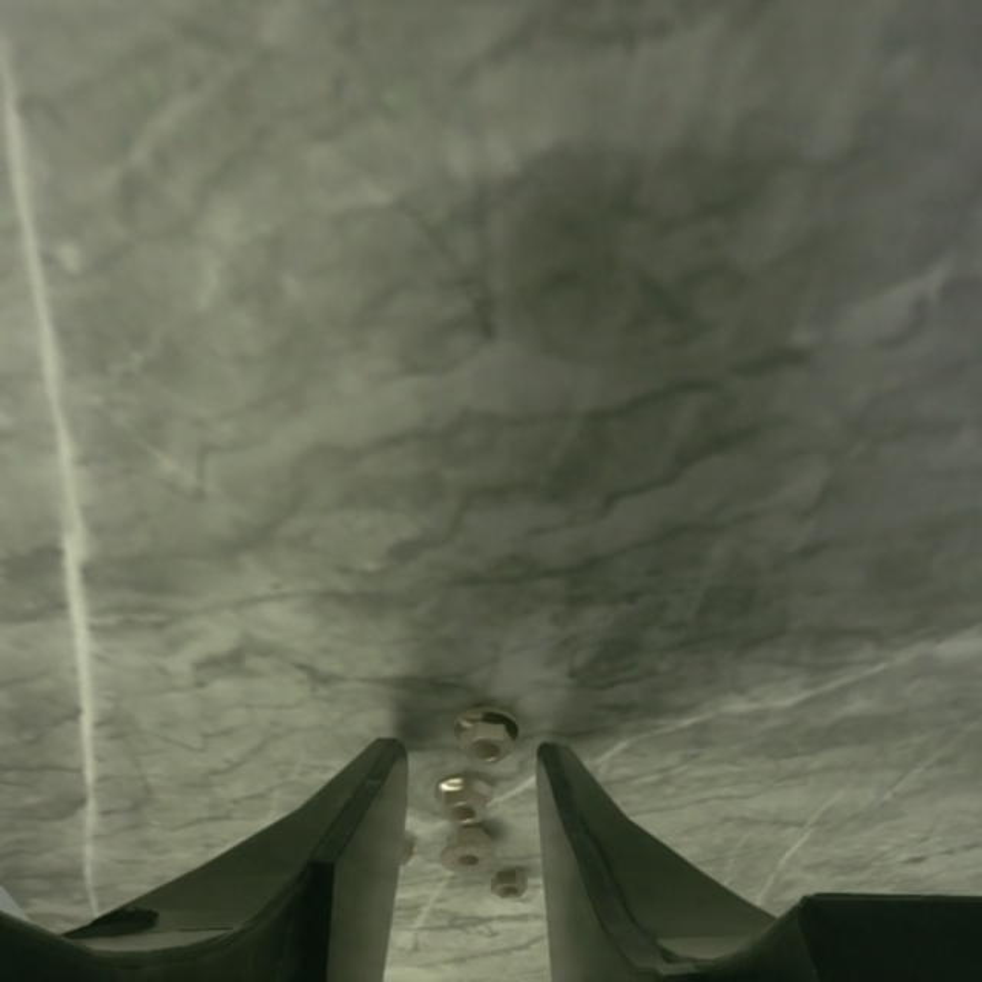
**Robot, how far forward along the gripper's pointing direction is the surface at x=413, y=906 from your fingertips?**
0.7 cm

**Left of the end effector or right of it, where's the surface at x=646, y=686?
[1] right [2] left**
1

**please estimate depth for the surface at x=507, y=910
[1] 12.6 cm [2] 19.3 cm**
2

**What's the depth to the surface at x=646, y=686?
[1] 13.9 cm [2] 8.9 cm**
1

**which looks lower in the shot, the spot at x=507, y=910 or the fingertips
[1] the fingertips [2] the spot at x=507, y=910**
2

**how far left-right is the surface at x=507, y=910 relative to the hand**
0.7 cm right

